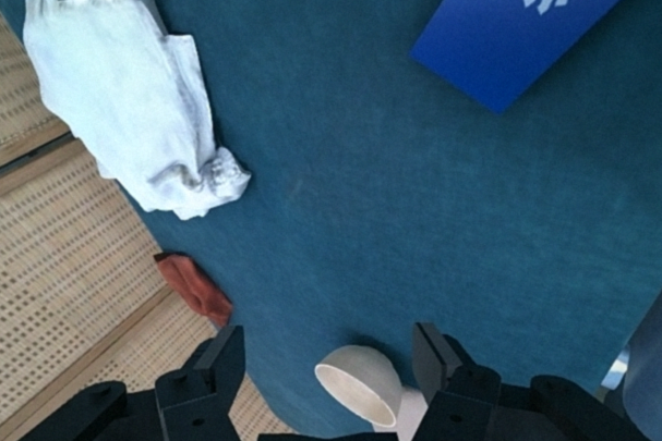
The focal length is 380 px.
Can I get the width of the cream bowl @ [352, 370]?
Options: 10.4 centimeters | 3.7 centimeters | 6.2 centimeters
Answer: 10.4 centimeters
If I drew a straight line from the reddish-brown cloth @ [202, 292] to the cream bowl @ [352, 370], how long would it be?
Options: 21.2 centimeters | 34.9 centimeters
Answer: 34.9 centimeters
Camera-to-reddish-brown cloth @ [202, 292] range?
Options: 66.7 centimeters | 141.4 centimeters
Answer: 66.7 centimeters
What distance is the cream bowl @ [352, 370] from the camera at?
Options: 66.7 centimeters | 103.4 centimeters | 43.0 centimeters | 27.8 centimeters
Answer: 43.0 centimeters
